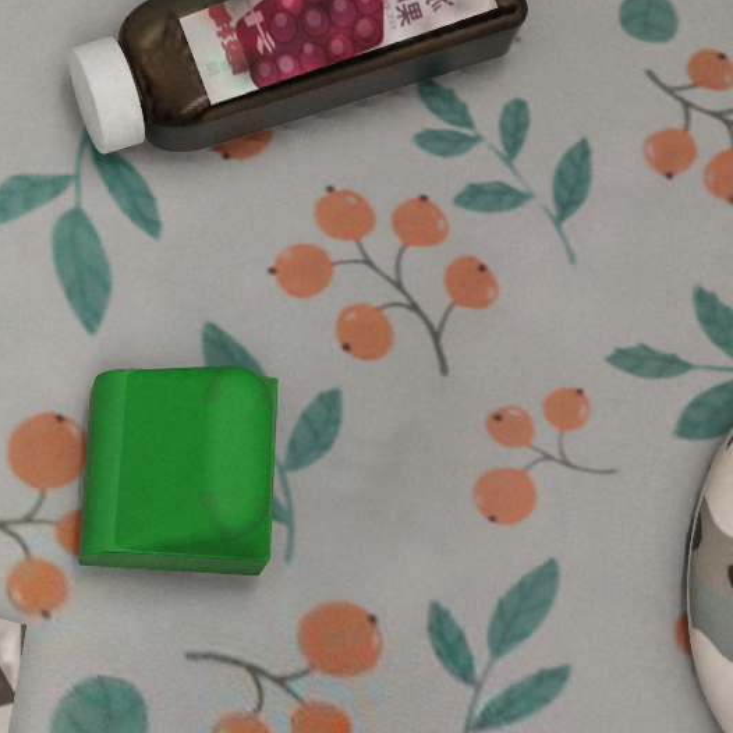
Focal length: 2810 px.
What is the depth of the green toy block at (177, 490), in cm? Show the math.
True size: about 7.5 cm
Endpoints: (173, 571), (185, 368)
Apparent size = sqrt((185 - 173)^2 + (571 - 368)^2) = 203 px
Depth = focal length * true size / apparent size = 2810 * 7.5 / 203 = 103.8 cm
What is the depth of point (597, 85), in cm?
106.4
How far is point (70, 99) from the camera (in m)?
1.054
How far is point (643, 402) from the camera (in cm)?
103.6
